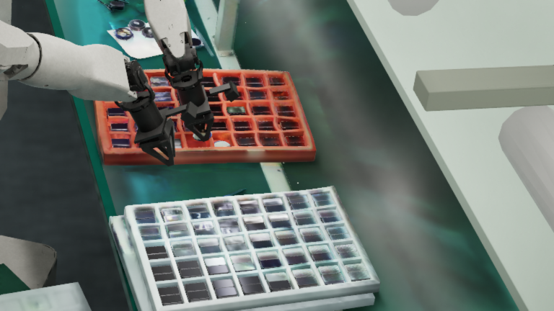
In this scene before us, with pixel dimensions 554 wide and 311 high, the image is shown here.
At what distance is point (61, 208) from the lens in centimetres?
495.4

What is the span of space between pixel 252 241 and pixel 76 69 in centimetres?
57.1

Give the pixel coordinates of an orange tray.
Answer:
[254, 154]

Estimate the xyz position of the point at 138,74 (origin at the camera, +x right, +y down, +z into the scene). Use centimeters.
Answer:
(-28.7, -16.9, 348.0)

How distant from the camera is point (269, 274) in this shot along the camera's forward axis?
3.50 meters

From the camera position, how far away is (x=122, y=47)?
13.947 feet

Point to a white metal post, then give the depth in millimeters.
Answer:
(227, 6), 4209 millimeters

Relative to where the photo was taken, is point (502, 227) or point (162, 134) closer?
point (502, 227)

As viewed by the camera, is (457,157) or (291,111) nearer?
(457,157)

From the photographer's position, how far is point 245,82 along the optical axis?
4115mm

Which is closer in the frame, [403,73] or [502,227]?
[502,227]

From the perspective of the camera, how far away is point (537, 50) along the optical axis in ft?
10.93

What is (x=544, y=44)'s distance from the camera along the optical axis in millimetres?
3353

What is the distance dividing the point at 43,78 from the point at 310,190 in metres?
0.77

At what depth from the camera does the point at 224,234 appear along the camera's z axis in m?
3.59

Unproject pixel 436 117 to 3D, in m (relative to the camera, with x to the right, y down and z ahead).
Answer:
(0.293, -0.070, 3.086)

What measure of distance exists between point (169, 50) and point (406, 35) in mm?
642

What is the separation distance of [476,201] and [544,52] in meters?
0.56

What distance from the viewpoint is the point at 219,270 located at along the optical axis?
137.74 inches
